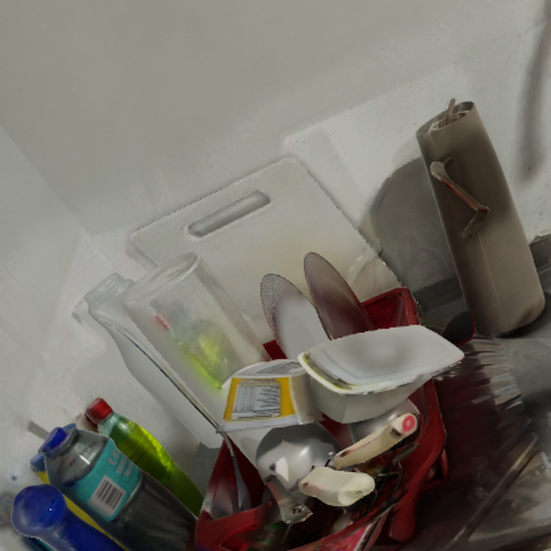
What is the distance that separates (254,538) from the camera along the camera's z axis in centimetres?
54.0

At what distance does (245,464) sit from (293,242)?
1.093ft

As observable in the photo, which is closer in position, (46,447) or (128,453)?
(46,447)

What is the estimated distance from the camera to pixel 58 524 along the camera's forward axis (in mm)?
515

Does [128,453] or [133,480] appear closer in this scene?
[133,480]

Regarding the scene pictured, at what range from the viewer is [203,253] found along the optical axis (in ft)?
2.86

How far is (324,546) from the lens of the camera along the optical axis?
0.46 meters

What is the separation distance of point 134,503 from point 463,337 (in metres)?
0.38

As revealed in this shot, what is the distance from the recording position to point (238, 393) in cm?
58.1

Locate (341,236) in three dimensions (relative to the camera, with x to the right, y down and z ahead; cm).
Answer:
(10.5, -5.0, 81.8)

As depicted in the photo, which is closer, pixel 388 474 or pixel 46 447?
pixel 388 474

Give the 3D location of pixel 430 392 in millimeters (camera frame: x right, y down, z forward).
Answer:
(171, 132, 557)

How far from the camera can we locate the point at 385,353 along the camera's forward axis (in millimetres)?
521

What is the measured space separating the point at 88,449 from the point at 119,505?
2.60 inches

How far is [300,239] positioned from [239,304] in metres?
0.15

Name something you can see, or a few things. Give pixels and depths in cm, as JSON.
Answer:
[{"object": "clear plastic jar", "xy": [205, 312], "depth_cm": 60.4}, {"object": "grey-brown flask", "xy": [492, 254], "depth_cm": 65.4}, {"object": "grey bottle", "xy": [153, 520], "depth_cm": 56.9}]

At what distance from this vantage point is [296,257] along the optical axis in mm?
845

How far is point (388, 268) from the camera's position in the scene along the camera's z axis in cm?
82.5
